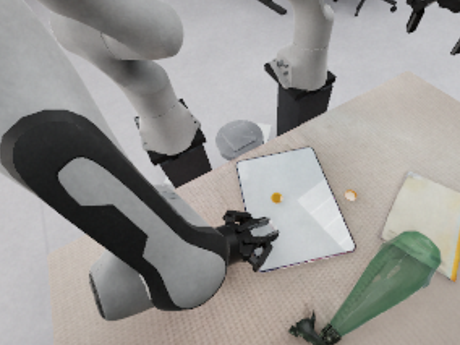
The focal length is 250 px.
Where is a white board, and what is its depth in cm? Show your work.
Location: (323, 219)
Edges: (282, 152), (308, 262)
Apparent size = √((308 - 282)² + (262 - 152)²) = 113 px
Actual size ≈ 29.5 cm
Depth = focal length × actual size / apparent size = 250 × 29.5 / 113 = 65.3 cm
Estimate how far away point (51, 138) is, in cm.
16.7
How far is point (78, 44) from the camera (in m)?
0.466
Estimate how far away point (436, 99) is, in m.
0.797
